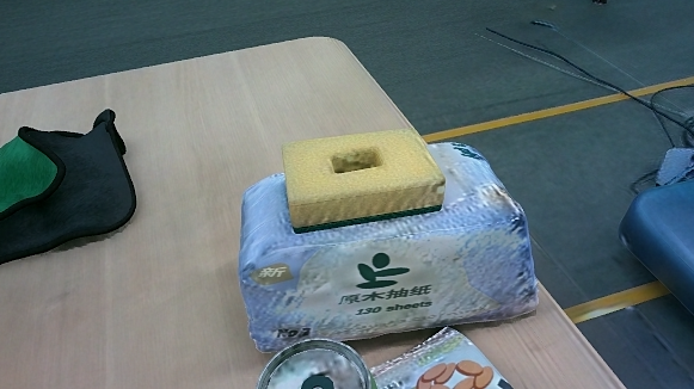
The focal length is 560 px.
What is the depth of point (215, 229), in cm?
55.1
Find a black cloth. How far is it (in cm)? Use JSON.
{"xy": [83, 201], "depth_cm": 55.6}
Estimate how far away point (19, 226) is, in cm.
54.0
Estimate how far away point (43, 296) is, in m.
0.49
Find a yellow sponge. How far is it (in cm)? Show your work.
Position in the image: (368, 171)
Opposite edges: (286, 188), (439, 168)
Apparent span = √((439 - 286)² + (188 - 168)²) = 154 px
Real span ≈ 10.6 cm
Depth = focal length × real span / apparent span = 560 × 10.6 / 154 = 38.5 cm
